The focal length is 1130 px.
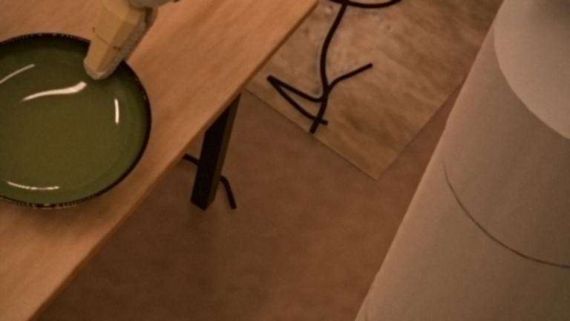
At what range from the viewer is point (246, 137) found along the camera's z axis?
1.735 metres

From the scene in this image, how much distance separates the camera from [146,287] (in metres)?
1.563

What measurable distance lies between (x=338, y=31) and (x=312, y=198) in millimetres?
337

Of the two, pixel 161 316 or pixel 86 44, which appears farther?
pixel 161 316

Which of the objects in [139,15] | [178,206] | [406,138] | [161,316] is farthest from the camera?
[406,138]

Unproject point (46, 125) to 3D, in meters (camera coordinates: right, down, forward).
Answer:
(-0.239, -0.035, 1.133)

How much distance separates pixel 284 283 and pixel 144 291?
0.199 m

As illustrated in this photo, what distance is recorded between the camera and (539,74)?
0.579 meters

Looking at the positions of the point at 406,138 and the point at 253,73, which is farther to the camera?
the point at 406,138

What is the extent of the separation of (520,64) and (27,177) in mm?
639

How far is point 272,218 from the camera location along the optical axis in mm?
1663

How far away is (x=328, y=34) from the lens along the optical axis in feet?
6.119

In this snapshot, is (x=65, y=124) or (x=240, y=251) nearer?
(x=65, y=124)

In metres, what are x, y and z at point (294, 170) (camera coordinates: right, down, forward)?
(0.014, 0.015, 1.718)

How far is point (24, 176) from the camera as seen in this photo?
110.0cm

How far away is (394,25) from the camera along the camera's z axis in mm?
1918

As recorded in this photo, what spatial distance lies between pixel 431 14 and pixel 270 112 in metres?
0.372

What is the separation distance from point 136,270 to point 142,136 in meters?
0.504

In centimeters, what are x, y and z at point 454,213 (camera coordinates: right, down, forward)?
(10.1, 3.2, 67.1)

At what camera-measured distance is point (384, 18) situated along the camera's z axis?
192.4cm

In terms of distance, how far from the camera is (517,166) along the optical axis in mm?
602

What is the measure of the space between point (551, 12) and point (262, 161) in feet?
3.730

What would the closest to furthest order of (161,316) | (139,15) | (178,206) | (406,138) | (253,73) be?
(139,15) < (253,73) < (161,316) < (178,206) < (406,138)
